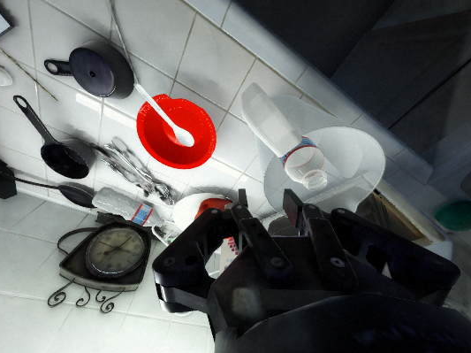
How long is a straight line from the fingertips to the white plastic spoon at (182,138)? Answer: Roughly 10.2 inches
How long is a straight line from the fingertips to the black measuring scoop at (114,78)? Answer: Roughly 12.0 inches
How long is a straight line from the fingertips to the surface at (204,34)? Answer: Roughly 11.0 inches
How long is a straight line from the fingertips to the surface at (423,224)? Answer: Roughly 12.1 inches
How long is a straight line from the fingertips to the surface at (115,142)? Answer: Roughly 14.6 inches
